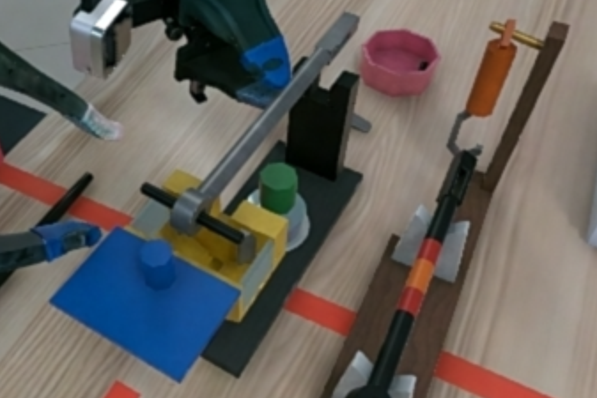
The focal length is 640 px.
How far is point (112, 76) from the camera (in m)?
0.609
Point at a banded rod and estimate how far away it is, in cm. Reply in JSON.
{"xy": [431, 253], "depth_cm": 38.5}
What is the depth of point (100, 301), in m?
0.319
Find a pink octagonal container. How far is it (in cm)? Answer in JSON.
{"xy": [378, 59], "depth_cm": 60.7}
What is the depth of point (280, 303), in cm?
42.8
